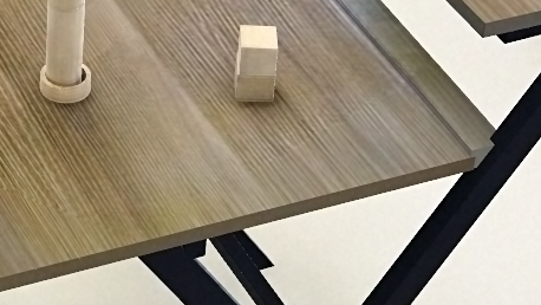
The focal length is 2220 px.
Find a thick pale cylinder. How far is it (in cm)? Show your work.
Pixel: (70, 40)
Edge pixels: (46, 43), (82, 44)
Span in the image = √((82 - 46)² + (44 - 43)²) = 36 px
Actual span ≈ 2.9 cm
Distance from the camera = focal length × actual span / span in the image = 2220 × 2.9 / 36 = 178.8 cm
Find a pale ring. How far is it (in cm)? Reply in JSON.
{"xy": [85, 89], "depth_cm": 177.4}
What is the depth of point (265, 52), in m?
1.76
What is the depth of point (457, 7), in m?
1.71
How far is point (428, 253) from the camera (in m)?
1.79
